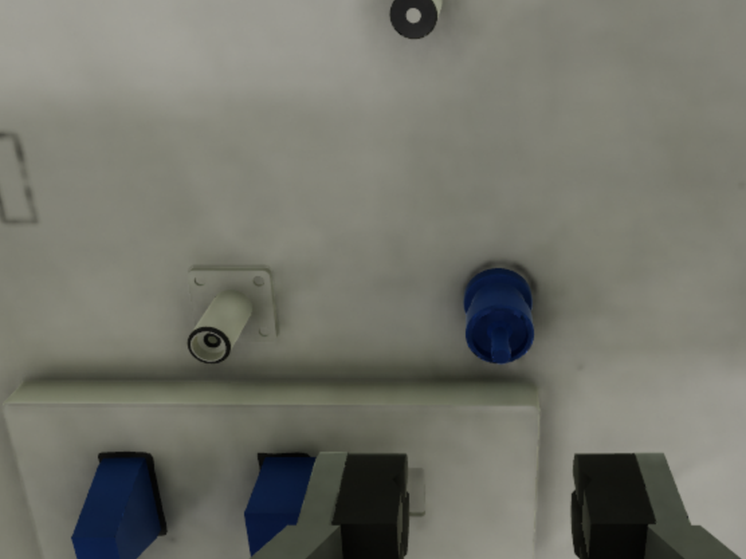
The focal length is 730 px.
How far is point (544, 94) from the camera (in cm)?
14.0
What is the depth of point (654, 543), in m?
0.103
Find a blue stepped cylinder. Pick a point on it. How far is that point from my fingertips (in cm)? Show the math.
Where the fingertips would meet: at (490, 477), depth ≈ 12.5 cm
Blue stepped cylinder: at (510, 310), depth ≈ 14.0 cm
Ahead = object depth − fingertip depth = 14.0 − 12.5 = 1.5 cm
Right of the fingertips ≈ 0.4 cm
Down from the fingertips ≈ -2.6 cm
Straight-line distance = √(ahead² + right² + down²) = √(1.5² + 0.4² + (-2.6)²) = 3.0 cm
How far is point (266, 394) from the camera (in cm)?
15.9
